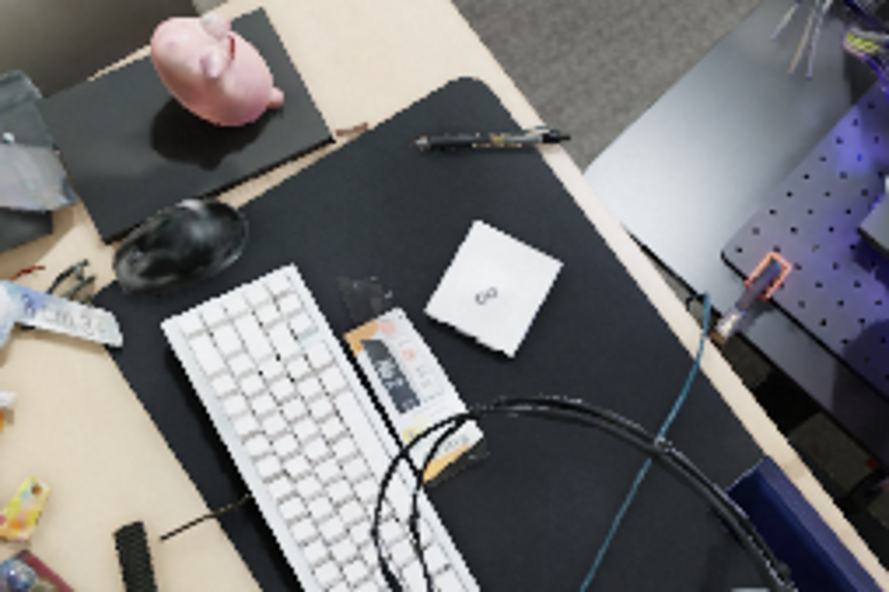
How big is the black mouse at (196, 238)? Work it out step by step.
Actual span ≈ 11.4 cm
Opposite edges: (115, 279), (240, 216)
Span in the image = √((240 − 115)² + (279 − 216)²) = 140 px
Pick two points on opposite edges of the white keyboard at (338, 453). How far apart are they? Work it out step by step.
Actual span ≈ 11.6 cm
Opposite edges: (255, 499), (388, 427)
Span in the image = √((388 − 255)² + (499 − 427)²) = 151 px
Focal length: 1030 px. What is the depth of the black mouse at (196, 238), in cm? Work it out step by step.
Depth = focal length × actual span / span in the image = 1030 × 11.4 / 140 = 83.9 cm
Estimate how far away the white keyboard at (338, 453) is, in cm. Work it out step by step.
Depth = focal length × actual span / span in the image = 1030 × 11.6 / 151 = 79.1 cm
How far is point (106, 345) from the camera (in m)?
0.863
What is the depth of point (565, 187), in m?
0.930
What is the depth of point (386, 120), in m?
0.931
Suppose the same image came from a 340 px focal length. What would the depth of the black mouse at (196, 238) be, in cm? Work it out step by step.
Depth = focal length × actual span / span in the image = 340 × 11.4 / 140 = 27.7 cm
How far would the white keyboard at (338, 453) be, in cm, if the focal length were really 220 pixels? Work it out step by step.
Depth = focal length × actual span / span in the image = 220 × 11.6 / 151 = 16.9 cm
